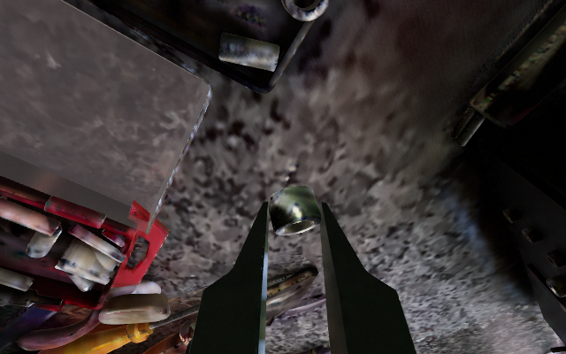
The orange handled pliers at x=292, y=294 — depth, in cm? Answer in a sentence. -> Relative to the camera, the orange handled pliers at x=292, y=294 sits at a depth of 21.3cm.
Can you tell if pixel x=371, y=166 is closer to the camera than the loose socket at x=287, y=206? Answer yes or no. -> no
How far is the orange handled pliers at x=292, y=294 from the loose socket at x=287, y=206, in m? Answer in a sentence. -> The actual distance between the orange handled pliers at x=292, y=294 and the loose socket at x=287, y=206 is close to 0.153m.
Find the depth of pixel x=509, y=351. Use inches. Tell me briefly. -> Pixel x=509, y=351 sits 13.7in from the camera.
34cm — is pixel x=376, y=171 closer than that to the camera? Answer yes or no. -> yes
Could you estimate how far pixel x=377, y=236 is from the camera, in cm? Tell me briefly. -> Pixel x=377, y=236 sits 19.8cm from the camera.
